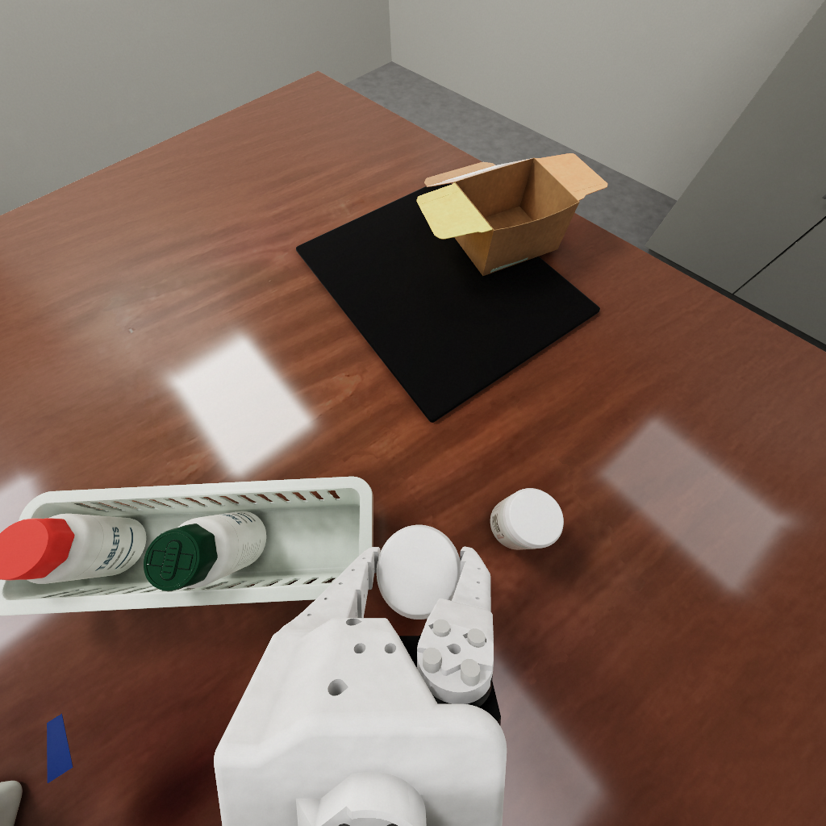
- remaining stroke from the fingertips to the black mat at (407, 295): 10 inches
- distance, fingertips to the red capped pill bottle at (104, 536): 9 inches
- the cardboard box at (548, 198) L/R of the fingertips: right
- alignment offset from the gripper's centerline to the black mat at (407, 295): left 0 inches, up 7 inches
